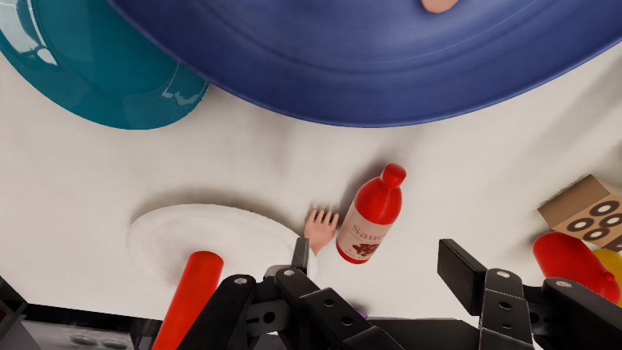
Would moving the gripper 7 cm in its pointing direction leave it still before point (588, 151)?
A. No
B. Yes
A
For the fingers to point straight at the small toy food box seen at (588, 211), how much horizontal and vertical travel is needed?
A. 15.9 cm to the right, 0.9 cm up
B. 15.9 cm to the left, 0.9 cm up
A
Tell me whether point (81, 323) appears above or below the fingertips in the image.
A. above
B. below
B
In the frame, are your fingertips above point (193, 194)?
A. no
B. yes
A
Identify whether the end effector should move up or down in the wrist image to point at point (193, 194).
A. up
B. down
A
